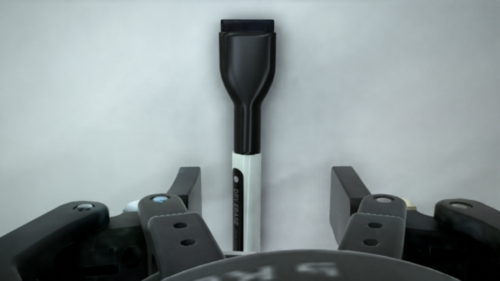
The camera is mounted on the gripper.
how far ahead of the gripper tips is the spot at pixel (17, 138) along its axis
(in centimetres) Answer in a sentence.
Moving straight along its axis, the tool tip reaches the level of the spot at pixel (17, 138) after 1.0 centimetres.

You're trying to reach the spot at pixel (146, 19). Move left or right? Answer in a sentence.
The side of the gripper that the spot at pixel (146, 19) is on is the left.

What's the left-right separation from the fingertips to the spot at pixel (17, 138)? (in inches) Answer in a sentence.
For the fingers to line up with the spot at pixel (17, 138), the hand should shift 3.6 inches to the left.

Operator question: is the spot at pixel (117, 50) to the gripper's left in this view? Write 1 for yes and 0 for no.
1

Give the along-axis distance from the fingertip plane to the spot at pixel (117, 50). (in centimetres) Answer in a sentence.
In the gripper's forward direction, the gap from the tips to the spot at pixel (117, 50) measures 1.0 centimetres.

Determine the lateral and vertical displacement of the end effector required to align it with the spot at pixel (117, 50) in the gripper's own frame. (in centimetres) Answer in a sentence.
In the end effector's frame, pointing the fingers straight at the spot at pixel (117, 50) calls for a shift of 5.3 centimetres to the left and 5.0 centimetres up.

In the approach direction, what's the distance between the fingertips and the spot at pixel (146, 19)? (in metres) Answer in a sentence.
Along where the gripper points, the separation between its tips and the spot at pixel (146, 19) is 0.010 metres.

